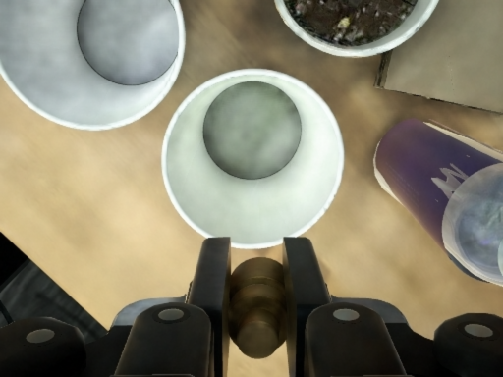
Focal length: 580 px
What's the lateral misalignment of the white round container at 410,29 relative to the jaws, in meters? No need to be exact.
right 0.07 meters

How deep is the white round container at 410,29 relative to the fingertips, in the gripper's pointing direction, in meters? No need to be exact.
0.15 meters

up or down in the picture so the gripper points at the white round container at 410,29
up

